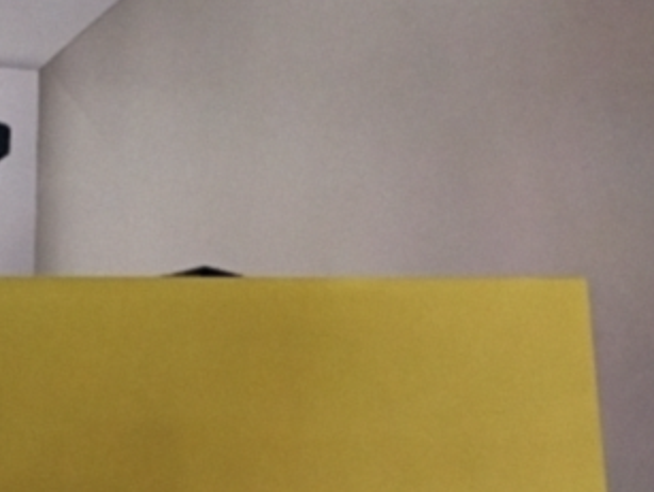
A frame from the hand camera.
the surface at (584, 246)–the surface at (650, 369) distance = 0.040 metres.
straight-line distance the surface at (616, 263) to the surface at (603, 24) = 0.061 metres.
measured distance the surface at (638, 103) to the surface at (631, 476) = 0.091 metres.
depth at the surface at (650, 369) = 0.314 metres.
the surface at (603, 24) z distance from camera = 0.338 metres.
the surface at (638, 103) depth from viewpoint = 0.324 metres.
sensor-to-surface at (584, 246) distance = 0.339 metres.
